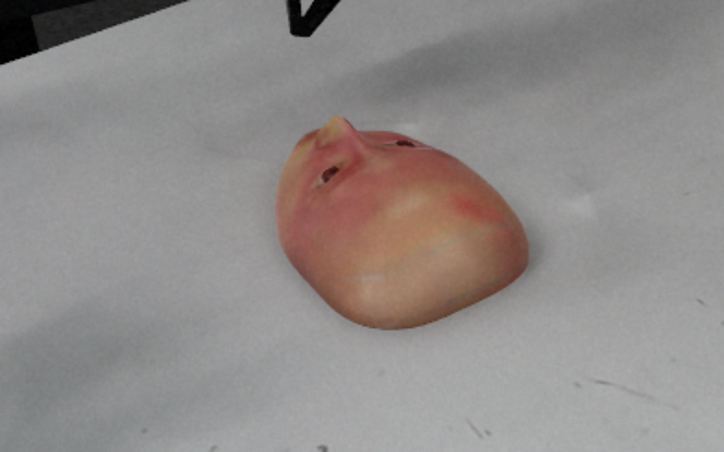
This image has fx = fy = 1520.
1. the depth at the surface at <137, 345>?
I'd estimate 0.939 m.
2. Distance of the surface at <588, 286> from the lens?
Approximately 0.945 m.
3. Tell me the distance from the viewpoint to the surface at <23, 128>.
I'd say 1.183 m.
4. Distance from camera to the surface at <170, 61>: does it exceed 3 m? (yes/no)
No.
5. Estimate how far the surface at <23, 128> lies from the surface at <281, 78> in the physical scene.
They're about 0.206 m apart.
6. Compute the norm of the vector from the surface at <170, 61> to the surface at <422, 91>.
About 0.221 m apart.
7. Camera distance of the surface at <422, 91>?
I'd say 1.169 m.
8. How far away from the viewer does the surface at <281, 78> sit?
Roughly 1.208 m from the viewpoint.
